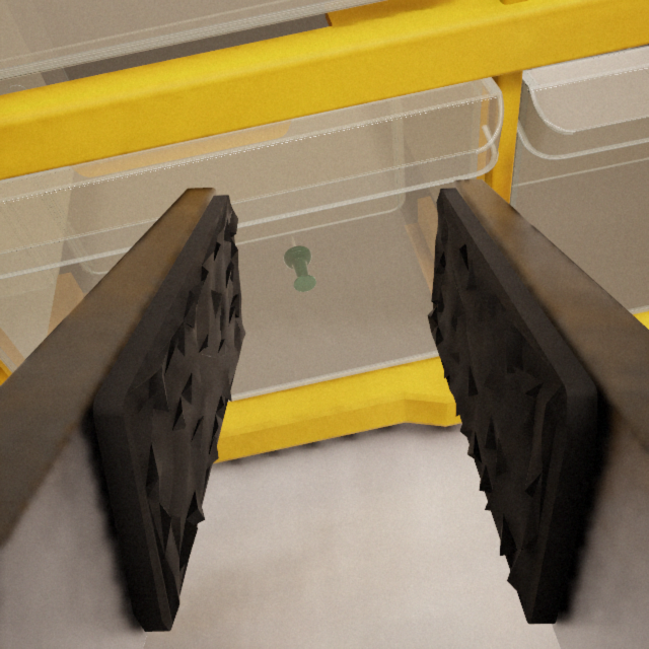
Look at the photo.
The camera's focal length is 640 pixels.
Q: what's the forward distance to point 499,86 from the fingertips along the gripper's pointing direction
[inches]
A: 1.4
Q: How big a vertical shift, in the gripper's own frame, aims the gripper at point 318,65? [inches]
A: 1.0 up
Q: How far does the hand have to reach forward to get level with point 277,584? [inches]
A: 1.2
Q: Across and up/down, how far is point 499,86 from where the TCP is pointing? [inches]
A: 1.2 right, 0.8 up
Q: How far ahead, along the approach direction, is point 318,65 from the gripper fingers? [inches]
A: 1.0
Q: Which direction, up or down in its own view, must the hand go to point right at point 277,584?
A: down
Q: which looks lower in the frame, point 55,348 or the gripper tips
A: point 55,348
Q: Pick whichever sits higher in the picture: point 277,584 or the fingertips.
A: the fingertips
